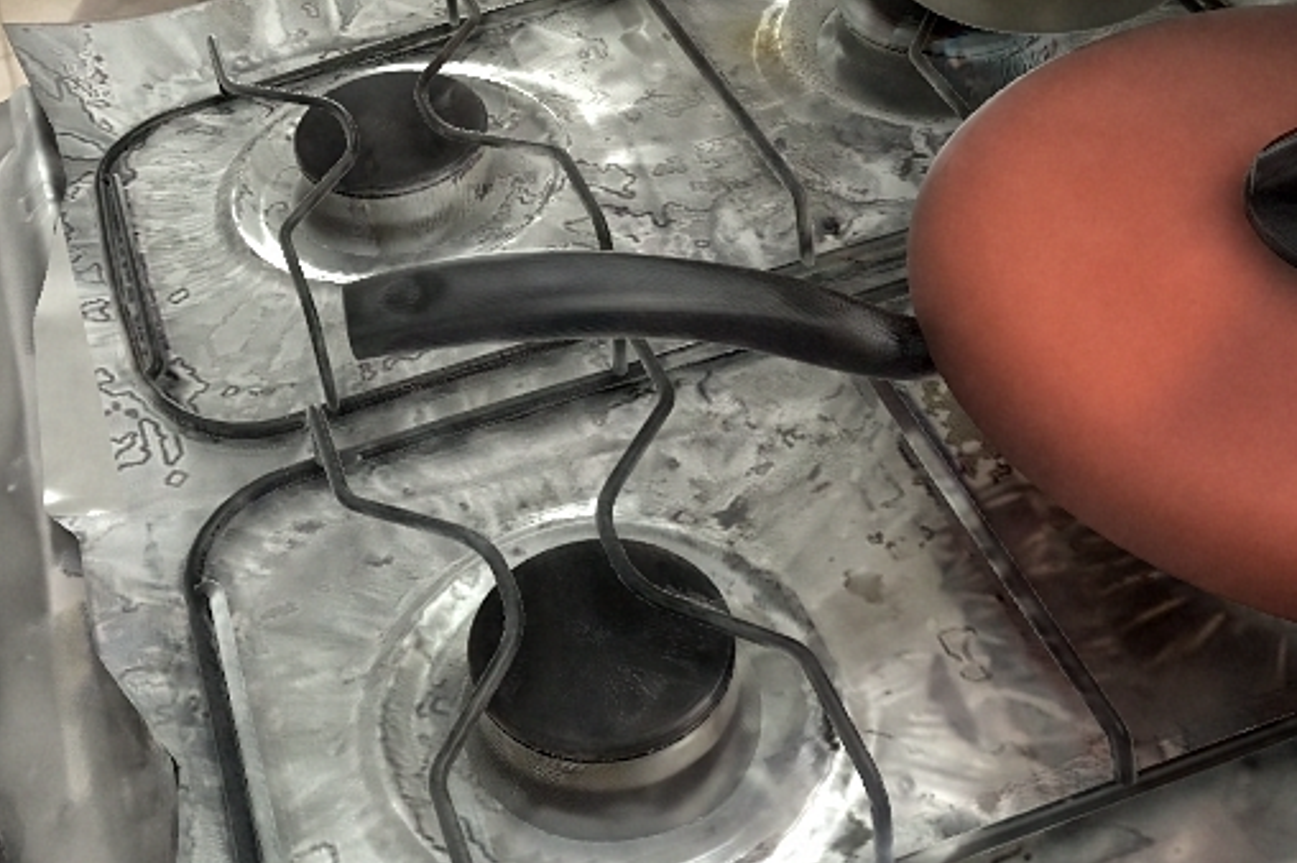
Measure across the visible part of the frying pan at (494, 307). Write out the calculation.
Actual size ~ 14.9 cm
Edge pixels: (342, 299), (918, 322)
Apparent size = sqrt((918 - 342)**2 + (322 - 299)**2) = 576 px
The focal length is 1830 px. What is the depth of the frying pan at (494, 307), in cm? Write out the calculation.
Distance = focal length * actual size / apparent size = 1830 * 14.9 / 576 = 47.3 cm
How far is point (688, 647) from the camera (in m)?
0.467
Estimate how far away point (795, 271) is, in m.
0.594
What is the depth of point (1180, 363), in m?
0.434
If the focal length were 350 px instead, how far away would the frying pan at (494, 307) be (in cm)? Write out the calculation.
Distance = focal length * actual size / apparent size = 350 * 14.9 / 576 = 9.1 cm
